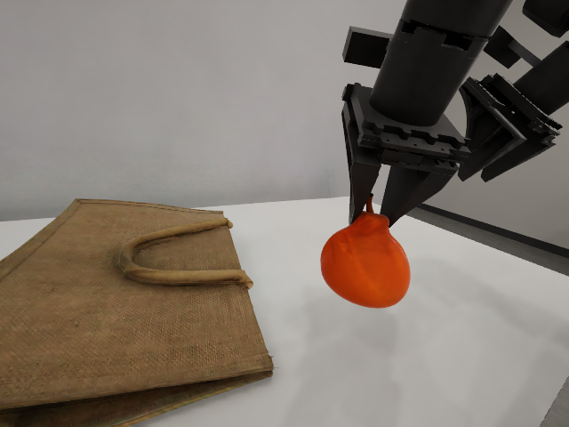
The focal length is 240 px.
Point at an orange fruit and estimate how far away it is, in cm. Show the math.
Location: (362, 278)
Edge pixels: (340, 296), (394, 237)
Size in pixels = sqrt((394 - 340)**2 + (296 - 237)**2) = 80 px
Actual size ~ 7.2 cm
Depth = focal length * actual size / size in pixels = 240 * 7.2 / 80 = 21.6 cm
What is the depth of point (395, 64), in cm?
16.5
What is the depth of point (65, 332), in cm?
20.8
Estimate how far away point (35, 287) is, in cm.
25.2
